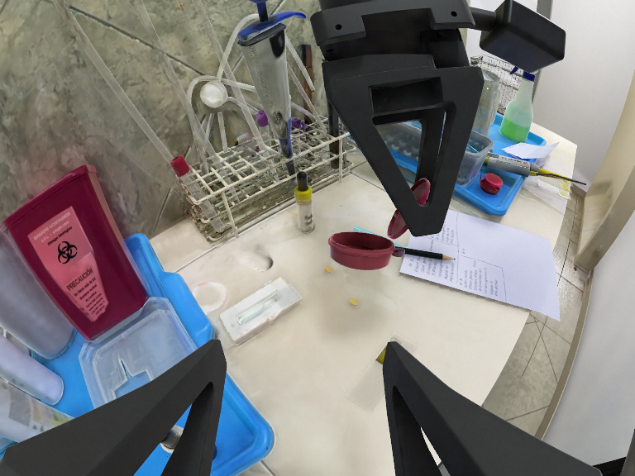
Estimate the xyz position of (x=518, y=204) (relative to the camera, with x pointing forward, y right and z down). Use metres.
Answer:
(0.384, 0.324, -0.054)

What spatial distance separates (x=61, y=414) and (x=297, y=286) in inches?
10.33

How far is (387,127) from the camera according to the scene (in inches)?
17.08

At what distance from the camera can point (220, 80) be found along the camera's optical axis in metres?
0.298

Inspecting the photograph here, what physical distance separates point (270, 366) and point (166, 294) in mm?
130

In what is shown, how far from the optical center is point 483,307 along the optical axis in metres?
0.265

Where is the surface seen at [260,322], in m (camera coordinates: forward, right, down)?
(0.256, -0.053, 0.078)

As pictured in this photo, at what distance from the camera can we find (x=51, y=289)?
0.184m

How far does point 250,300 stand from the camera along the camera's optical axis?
0.273 m

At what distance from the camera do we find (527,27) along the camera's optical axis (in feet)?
0.301

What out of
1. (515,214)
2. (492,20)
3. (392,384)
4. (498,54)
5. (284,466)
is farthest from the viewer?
(515,214)

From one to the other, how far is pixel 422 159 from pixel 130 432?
177 millimetres

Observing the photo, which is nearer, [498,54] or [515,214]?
[498,54]

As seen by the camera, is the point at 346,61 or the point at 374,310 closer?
the point at 346,61

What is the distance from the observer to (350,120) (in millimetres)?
108

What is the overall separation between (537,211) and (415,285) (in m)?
0.277

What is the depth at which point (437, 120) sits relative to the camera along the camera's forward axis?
152mm
